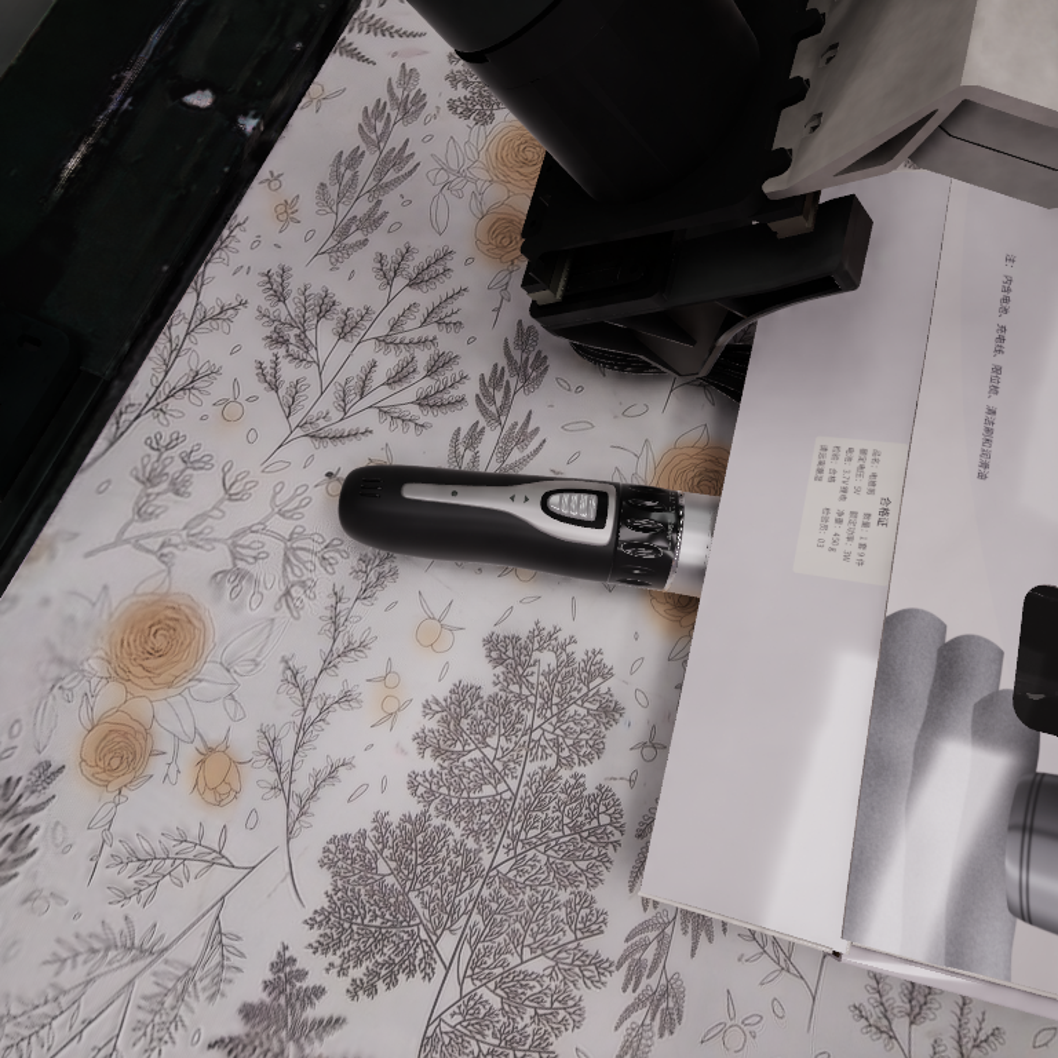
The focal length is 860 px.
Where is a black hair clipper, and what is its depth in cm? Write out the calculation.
Position in the image: (413, 521)
Edge pixels: (340, 494), (710, 546)
Apparent size = sqrt((710 - 340)**2 + (546 - 494)**2) = 374 px
Actual size ~ 13.2 cm
Distance from the camera = focal length * actual size / apparent size = 860 * 13.2 / 374 = 30.4 cm
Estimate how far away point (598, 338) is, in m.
0.29
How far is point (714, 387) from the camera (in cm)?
34.5
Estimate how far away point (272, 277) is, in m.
0.37
